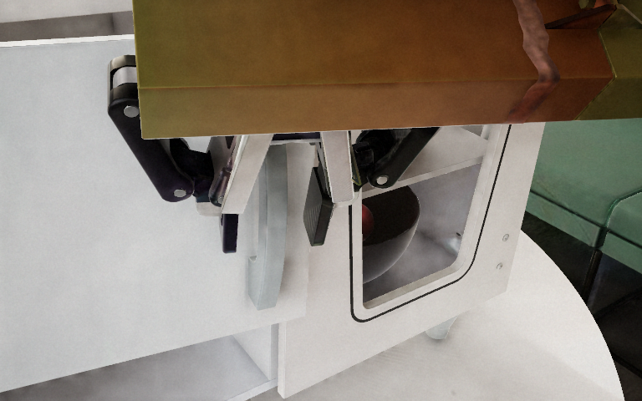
Give the depth of the spot at x=445, y=29 relative to the camera. Report lengths in inches. Roughly is fine. Leave out the unit.
Answer: 5
Which is farther from the spot the photo was taken from, the spot at x=345, y=230 or the spot at x=343, y=6?
Answer: spot at x=345, y=230
Which is farther out, the spot at x=488, y=158 or the spot at x=201, y=165?
Answer: spot at x=488, y=158
What's the straight distance from the spot at x=488, y=158 over to the spot at x=343, y=6, in inches? Roughly is fine. Leave out the unit.
Answer: 16
What is the distance between the spot at x=201, y=165 and the spot at x=345, y=230, measured point to point, in inches? Roughly is fine. Leave out the unit.
Answer: 7
